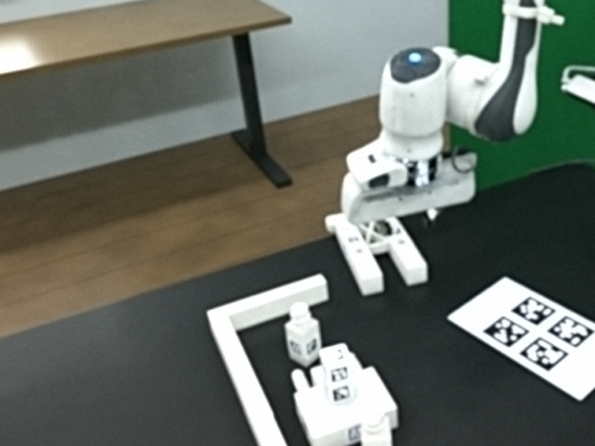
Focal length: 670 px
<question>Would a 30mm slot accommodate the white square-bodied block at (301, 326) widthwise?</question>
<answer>No.</answer>
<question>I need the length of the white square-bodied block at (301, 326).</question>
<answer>close to 85mm</answer>
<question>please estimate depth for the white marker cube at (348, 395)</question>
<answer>Close to 773mm.</answer>
